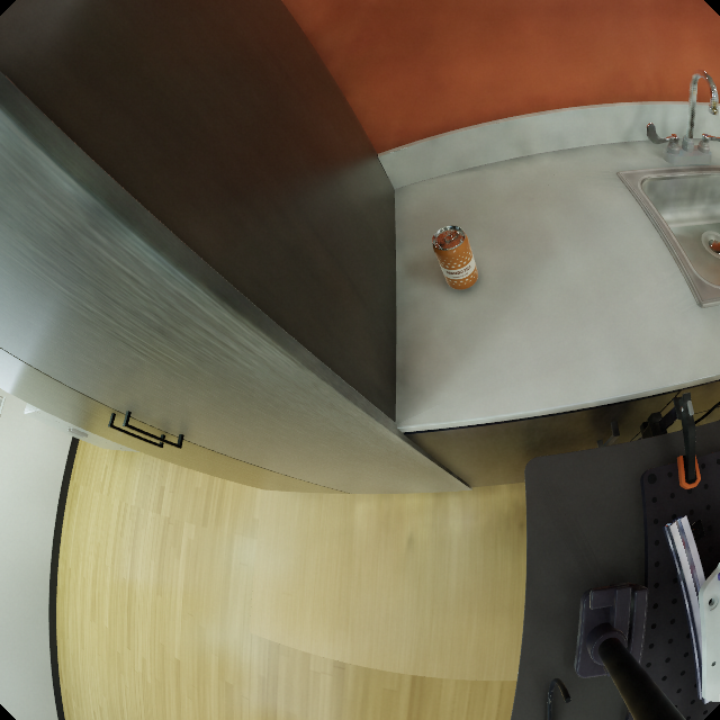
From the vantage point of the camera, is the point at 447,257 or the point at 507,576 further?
the point at 507,576

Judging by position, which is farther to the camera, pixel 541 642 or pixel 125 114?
pixel 541 642

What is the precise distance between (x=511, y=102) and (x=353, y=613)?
171.7 cm

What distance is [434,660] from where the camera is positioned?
901mm

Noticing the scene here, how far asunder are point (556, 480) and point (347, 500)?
3.820ft

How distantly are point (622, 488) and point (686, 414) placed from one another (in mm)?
116

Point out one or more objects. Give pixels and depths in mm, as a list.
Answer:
- orange drink can (461, 264): 503 mm

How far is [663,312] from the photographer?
1.227 ft

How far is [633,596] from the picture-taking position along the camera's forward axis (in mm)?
206

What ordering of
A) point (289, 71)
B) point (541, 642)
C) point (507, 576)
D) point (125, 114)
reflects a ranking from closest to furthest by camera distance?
point (125, 114) < point (541, 642) < point (289, 71) < point (507, 576)

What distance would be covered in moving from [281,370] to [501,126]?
707 millimetres

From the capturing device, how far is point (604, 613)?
0.742 ft

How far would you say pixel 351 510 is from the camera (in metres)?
1.348

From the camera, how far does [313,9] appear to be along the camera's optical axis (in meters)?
0.402

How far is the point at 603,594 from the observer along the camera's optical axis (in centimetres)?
22.9

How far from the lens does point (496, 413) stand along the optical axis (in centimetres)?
44.2

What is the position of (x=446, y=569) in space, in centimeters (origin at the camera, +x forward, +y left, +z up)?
(107.2, -31.6, -77.1)

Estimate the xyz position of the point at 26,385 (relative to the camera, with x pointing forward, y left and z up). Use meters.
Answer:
(0.475, 0.698, -0.053)
